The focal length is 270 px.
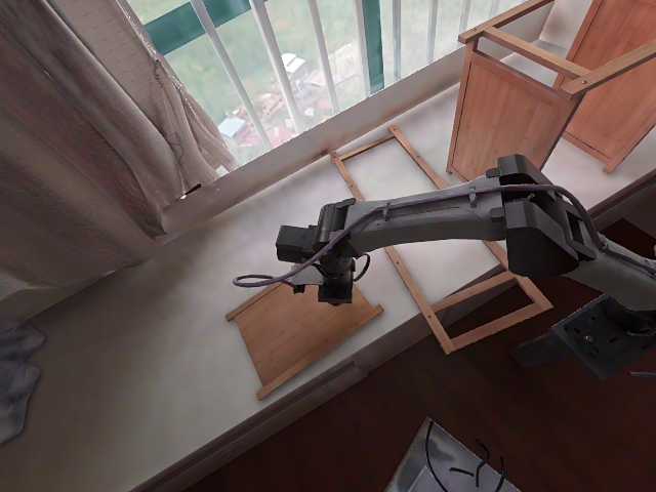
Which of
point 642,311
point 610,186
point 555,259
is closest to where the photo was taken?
point 555,259

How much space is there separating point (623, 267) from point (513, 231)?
0.197m

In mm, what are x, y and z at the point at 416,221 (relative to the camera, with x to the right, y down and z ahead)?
(103, -28, 318)

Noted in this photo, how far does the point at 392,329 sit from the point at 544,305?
301mm

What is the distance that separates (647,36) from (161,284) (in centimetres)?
121.2

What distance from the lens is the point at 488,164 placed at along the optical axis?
23.51 inches

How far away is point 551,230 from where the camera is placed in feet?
0.871

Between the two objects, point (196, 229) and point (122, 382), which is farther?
point (196, 229)

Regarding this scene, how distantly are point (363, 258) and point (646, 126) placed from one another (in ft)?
2.060

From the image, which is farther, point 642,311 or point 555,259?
point 642,311

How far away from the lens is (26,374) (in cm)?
75.7

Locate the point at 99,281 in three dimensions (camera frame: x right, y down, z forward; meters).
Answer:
(-0.727, 0.113, 0.871)

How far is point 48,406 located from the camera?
696 mm

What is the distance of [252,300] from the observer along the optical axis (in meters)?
0.697

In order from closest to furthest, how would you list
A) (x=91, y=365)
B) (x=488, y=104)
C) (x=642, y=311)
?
(x=642, y=311) < (x=488, y=104) < (x=91, y=365)

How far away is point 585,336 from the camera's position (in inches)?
18.68

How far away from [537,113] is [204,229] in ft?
2.847

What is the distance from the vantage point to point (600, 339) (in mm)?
472

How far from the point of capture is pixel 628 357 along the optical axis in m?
0.477

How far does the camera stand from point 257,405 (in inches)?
22.94

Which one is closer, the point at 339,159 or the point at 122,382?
the point at 122,382

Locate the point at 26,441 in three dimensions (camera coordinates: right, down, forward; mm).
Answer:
(-734, 475, 664)

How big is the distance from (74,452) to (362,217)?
0.849m
